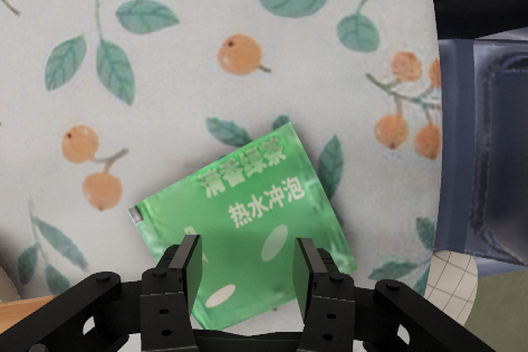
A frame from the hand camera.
How far should the end effector advance along its axis to be level with the surface at (x=143, y=40), in centimeters? 3.9
Could you estimate how far the surface at (x=36, y=192) is from the camera, in centimeters? 18.8
For the next grasp on the surface at (x=143, y=40), shift left or shift right? left
Is the surface at (x=36, y=192) further left than the gripper is? Yes or no? Yes.
My hand camera: how far up or down to the surface at (x=143, y=40) from my aim, in centimeters? 10.2 up
